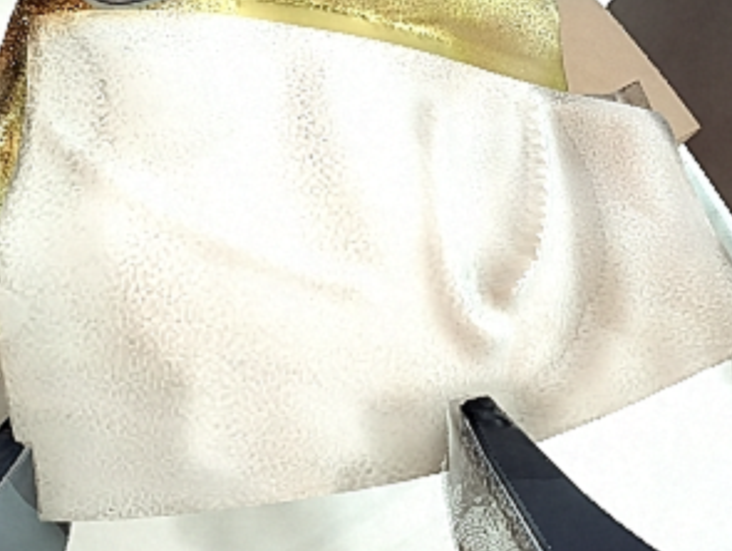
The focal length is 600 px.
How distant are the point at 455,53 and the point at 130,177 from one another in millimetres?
74

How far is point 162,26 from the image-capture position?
9.0 cm

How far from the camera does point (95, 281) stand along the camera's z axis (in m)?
0.081

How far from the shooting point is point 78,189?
8.2cm

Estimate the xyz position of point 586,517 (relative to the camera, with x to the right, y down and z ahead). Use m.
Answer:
(0.029, 0.033, 0.072)

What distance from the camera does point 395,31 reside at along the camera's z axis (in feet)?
0.379

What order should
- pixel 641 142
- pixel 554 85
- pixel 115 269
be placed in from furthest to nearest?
pixel 554 85 > pixel 641 142 > pixel 115 269

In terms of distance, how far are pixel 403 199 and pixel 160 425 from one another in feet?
0.167

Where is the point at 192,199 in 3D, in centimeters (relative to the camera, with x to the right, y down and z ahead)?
(-2.5, -1.1, 8.5)

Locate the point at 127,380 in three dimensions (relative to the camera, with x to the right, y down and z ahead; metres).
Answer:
(-0.035, 0.016, 0.083)

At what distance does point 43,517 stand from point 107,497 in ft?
0.041

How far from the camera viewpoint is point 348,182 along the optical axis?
90 mm

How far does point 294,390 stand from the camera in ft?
0.295

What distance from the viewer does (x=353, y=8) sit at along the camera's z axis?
0.113m

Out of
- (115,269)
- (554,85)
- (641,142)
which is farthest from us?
(554,85)

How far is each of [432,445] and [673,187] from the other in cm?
6.5

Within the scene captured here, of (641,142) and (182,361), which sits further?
(641,142)

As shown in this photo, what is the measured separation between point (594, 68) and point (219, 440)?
22.0 centimetres

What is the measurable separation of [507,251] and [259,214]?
0.135 feet

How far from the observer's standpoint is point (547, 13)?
0.141 m

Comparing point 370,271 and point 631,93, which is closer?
point 370,271

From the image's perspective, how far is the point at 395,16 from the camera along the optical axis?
11.7 centimetres

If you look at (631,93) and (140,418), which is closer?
(140,418)
